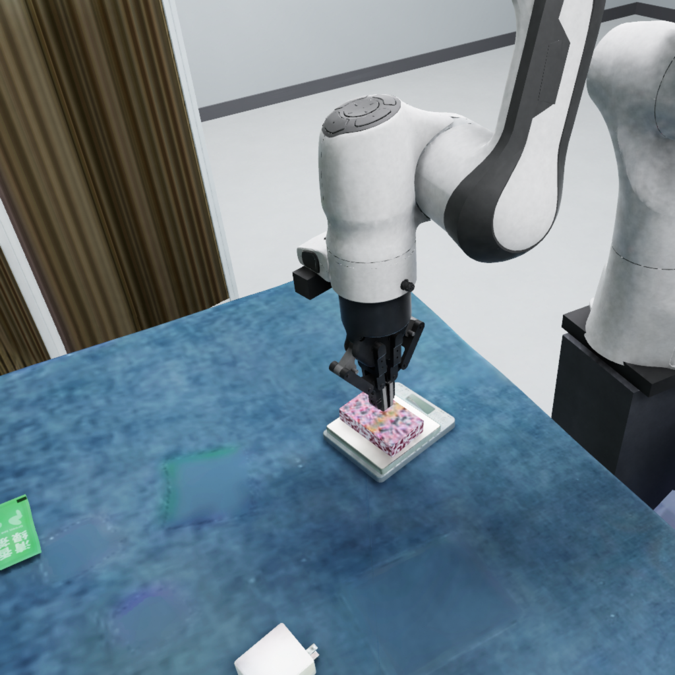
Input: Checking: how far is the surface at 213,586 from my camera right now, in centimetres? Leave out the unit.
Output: 69.1
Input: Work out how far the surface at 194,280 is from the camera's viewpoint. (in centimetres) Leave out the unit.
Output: 180.5
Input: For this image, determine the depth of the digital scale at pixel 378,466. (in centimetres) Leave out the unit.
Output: 77.4
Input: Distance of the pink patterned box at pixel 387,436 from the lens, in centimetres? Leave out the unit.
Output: 78.4
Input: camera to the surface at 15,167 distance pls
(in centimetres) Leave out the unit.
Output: 138.8
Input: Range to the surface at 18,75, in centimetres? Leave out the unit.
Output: 132.3
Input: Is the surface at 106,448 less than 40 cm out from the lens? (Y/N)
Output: N
